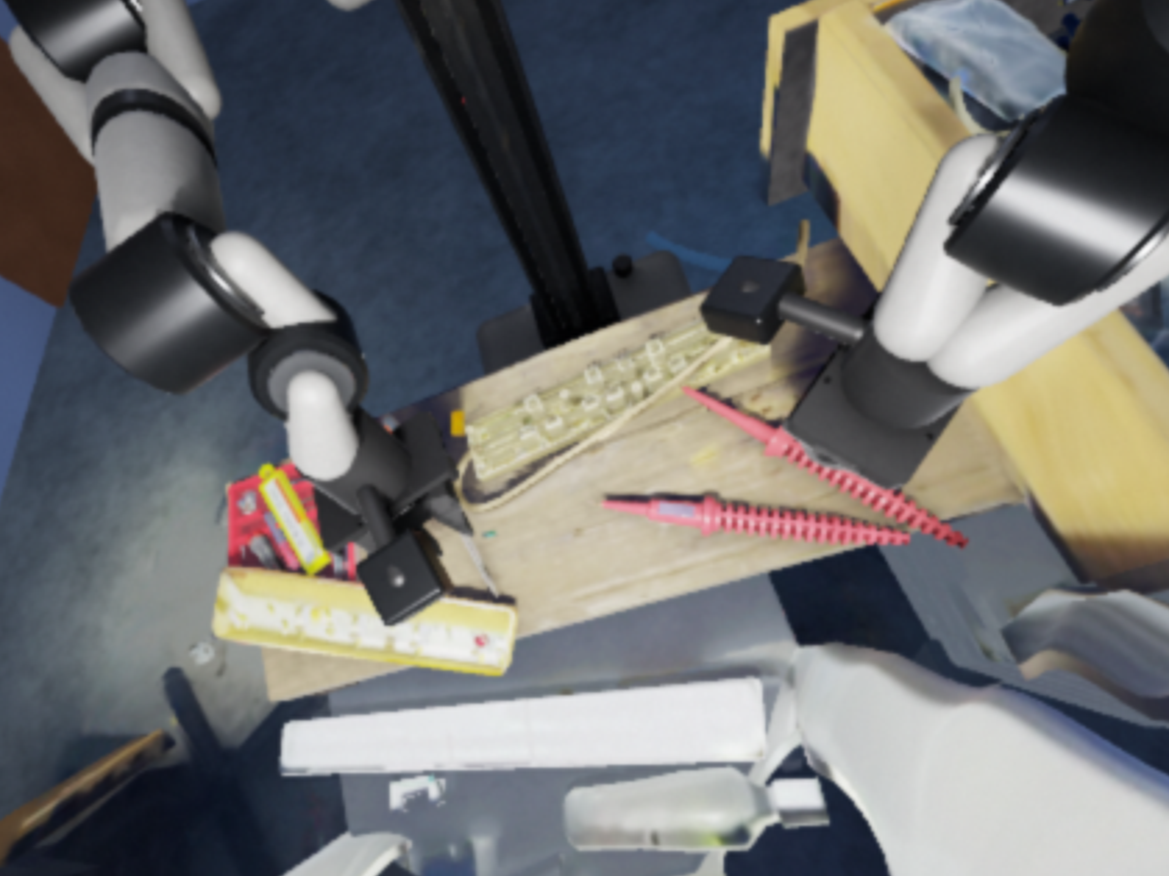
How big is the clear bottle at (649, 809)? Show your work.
True size ≈ 15.8 cm
Opposite edges: (562, 809), (776, 809)
Apparent size = 776 - 562 = 214 px
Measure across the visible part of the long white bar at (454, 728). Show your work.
True size ≈ 43.2 cm
Opposite edges: (284, 734), (764, 719)
Apparent size = √((764 - 284)² + (734 - 719)²) = 480 px
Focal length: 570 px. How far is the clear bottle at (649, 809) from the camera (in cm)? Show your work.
Distance = focal length · true size / apparent size = 570 · 15.8 / 214 = 42.1 cm
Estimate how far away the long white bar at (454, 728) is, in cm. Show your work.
Distance = focal length · true size / apparent size = 570 · 43.2 / 480 = 51.3 cm
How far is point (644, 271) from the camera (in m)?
1.190
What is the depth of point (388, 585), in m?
0.322
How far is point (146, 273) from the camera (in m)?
0.235
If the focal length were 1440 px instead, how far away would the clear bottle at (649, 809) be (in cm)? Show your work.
Distance = focal length · true size / apparent size = 1440 · 15.8 / 214 = 106.3 cm
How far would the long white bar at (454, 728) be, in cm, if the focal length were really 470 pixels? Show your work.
Distance = focal length · true size / apparent size = 470 · 43.2 / 480 = 42.3 cm
